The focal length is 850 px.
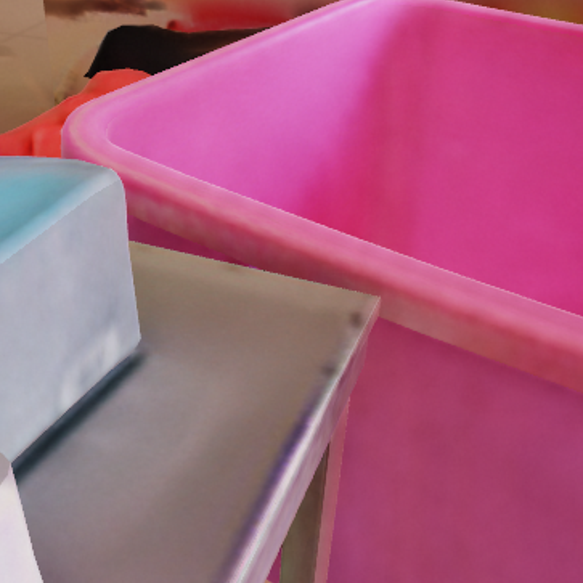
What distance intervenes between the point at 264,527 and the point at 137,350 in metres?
0.085

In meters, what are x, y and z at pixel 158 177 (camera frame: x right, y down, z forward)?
(-0.061, -0.052, 0.394)

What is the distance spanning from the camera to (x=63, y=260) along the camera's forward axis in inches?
8.59

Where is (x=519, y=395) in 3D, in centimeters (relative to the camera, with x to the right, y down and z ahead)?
(9.5, 4.4, 36.3)

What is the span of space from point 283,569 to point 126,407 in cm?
15.8

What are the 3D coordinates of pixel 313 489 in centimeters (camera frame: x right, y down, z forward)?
(0.9, 8.1, 34.5)

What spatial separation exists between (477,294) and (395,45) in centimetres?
41.6

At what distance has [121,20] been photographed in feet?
6.953

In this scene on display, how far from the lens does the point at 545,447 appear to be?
1.226ft

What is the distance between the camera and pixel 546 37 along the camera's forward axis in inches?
25.54

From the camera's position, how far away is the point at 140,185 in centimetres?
39.2

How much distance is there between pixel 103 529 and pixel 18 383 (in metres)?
0.044

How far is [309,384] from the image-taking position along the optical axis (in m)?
0.270

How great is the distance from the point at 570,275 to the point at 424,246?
0.410ft

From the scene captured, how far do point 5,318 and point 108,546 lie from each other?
0.063 metres

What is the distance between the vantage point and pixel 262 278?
322 mm

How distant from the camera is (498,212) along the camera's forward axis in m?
0.715

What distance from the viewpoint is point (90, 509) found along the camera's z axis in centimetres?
21.9
